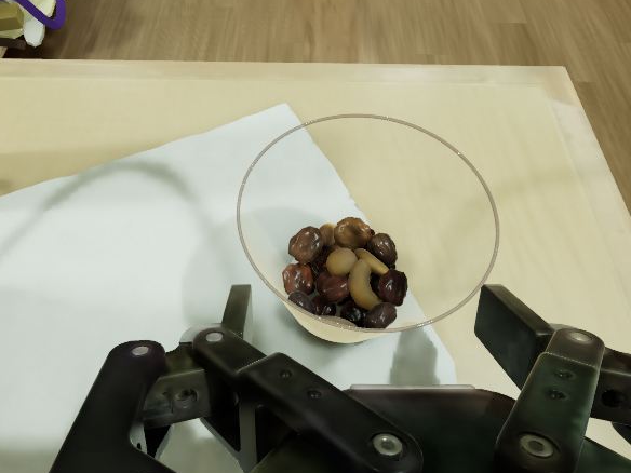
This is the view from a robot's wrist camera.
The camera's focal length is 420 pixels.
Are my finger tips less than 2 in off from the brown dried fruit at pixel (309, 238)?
yes
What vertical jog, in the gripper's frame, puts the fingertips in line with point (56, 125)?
2.4 in up
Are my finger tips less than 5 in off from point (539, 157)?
no
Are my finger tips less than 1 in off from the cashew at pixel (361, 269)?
yes
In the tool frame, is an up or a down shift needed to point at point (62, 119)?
up
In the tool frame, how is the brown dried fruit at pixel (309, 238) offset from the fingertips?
0.7 in to the left / 0.6 in up / 1.0 in forward
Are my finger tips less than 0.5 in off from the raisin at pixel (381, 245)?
no
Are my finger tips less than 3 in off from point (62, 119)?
no
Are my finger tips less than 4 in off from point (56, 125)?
no
